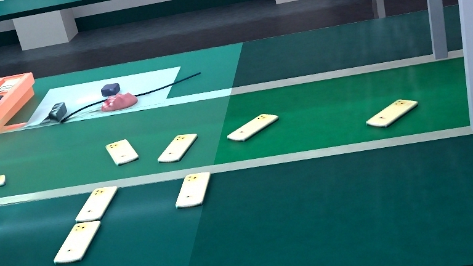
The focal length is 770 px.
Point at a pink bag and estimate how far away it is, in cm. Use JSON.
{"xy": [125, 103], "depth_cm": 193.3}
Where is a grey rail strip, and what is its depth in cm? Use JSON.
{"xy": [25, 198], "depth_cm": 153.7}
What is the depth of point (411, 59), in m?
1.833
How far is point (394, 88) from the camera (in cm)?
168.3
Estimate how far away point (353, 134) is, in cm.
150.3
